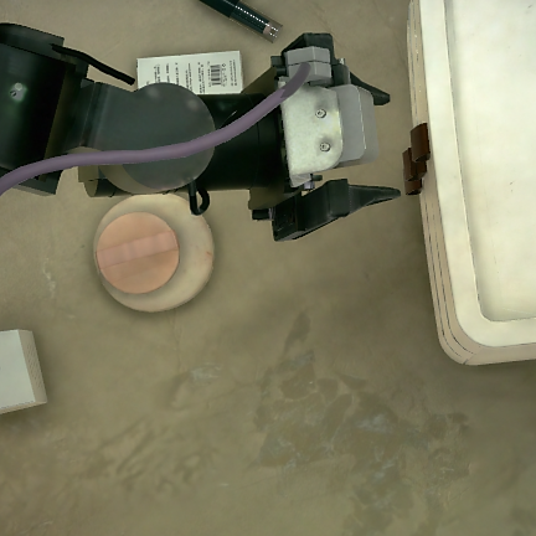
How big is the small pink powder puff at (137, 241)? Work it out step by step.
Actual size: about 6.1 cm
Endpoints: (137, 210), (137, 294)
Size in pixels = 294 - 210 = 84 px
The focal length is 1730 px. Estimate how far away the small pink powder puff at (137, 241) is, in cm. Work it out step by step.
Distance from the camera = focal length * actual size / size in pixels = 1730 * 6.1 / 84 = 125.6 cm
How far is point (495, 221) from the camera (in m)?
1.050
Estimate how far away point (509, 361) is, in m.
1.281
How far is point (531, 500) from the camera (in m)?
1.271
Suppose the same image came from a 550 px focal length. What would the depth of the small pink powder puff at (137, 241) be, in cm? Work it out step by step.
Distance from the camera = focal length * actual size / size in pixels = 550 * 6.1 / 84 = 39.9 cm
